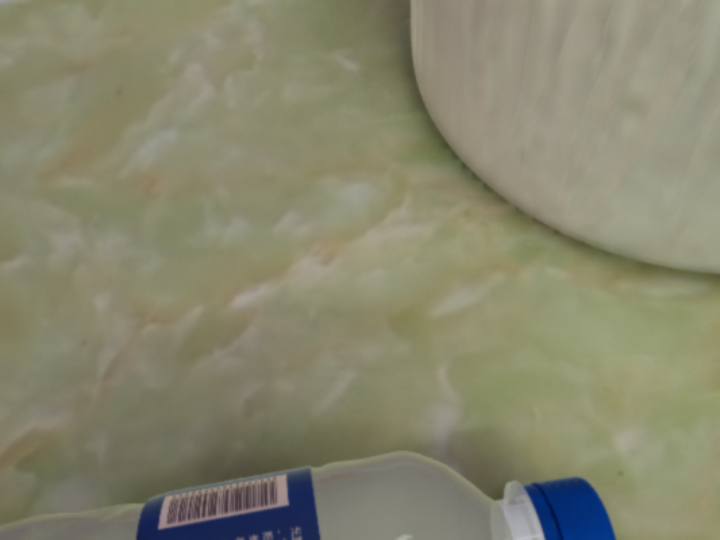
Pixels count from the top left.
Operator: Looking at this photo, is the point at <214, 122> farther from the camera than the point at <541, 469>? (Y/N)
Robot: Y
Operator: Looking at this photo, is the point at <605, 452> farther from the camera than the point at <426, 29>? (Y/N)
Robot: N
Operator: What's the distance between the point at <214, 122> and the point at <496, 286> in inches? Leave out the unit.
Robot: 5.2
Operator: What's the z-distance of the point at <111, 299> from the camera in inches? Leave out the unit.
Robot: 10.5
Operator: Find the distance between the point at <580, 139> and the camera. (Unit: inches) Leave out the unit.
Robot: 9.2
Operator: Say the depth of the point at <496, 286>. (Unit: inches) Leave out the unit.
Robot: 10.5
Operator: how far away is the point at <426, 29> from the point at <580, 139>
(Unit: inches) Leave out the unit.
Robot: 3.0
